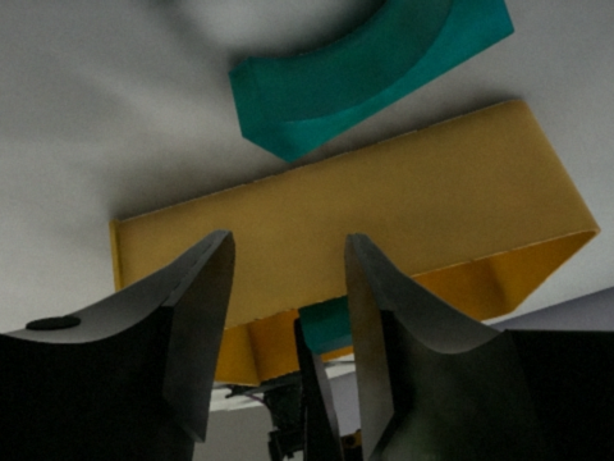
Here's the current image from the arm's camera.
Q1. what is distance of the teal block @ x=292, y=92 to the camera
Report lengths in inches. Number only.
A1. 6

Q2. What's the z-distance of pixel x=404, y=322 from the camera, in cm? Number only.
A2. 8

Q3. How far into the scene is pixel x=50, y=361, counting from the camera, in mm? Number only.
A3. 54

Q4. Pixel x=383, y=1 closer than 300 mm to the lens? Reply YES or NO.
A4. YES

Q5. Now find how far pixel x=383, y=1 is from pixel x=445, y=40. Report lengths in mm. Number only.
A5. 28

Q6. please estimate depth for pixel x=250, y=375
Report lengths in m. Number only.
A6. 0.34

